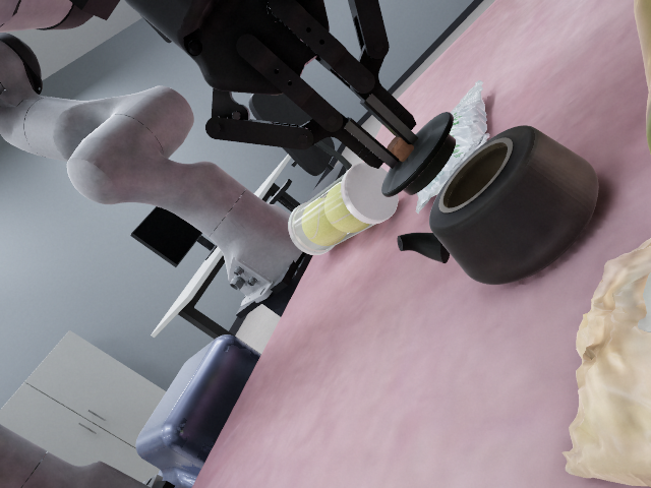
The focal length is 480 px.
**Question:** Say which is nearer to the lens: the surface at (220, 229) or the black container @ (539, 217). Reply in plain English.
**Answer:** The black container @ (539, 217), I think.

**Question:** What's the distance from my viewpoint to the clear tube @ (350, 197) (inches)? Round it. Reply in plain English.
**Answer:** Estimated at 21 inches.

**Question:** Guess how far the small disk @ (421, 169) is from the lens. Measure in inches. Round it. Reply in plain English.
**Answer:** Looks like 10 inches.

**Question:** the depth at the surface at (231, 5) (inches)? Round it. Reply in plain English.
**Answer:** 10 inches or so.

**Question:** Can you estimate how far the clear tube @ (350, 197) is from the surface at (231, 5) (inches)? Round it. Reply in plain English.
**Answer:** approx 12 inches

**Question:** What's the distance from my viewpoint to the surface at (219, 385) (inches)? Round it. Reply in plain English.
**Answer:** About 31 inches.

